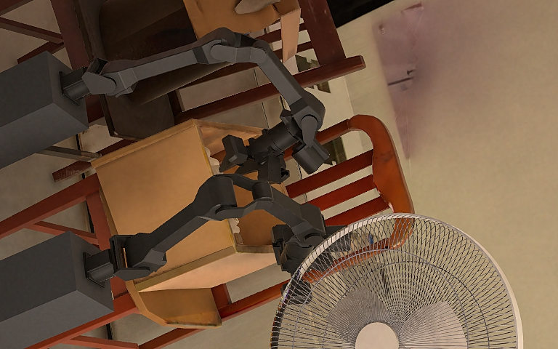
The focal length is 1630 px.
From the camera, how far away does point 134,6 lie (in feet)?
12.524

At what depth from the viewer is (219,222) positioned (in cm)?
350.3

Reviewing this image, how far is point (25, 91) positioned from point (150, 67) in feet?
0.936

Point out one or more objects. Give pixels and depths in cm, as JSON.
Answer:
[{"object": "white floor fan", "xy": [373, 331], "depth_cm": 307.4}]

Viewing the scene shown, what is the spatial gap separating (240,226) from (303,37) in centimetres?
71.9

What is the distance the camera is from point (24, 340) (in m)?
3.468

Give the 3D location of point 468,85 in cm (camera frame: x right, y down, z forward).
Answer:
(49.3, -23.2, 424.5)

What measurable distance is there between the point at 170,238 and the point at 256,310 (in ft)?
2.498

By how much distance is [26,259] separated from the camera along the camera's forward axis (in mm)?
3406

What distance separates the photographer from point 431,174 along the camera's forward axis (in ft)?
13.799

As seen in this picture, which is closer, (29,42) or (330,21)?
(330,21)

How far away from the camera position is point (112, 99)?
12.433 feet

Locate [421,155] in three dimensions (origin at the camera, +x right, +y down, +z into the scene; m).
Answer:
(0.369, -0.050, 4.240)

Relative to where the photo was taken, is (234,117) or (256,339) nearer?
(256,339)

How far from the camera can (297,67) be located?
4.526m

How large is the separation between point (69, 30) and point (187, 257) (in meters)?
0.663

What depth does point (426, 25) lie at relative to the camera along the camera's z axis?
14.335 ft

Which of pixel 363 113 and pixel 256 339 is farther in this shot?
pixel 363 113
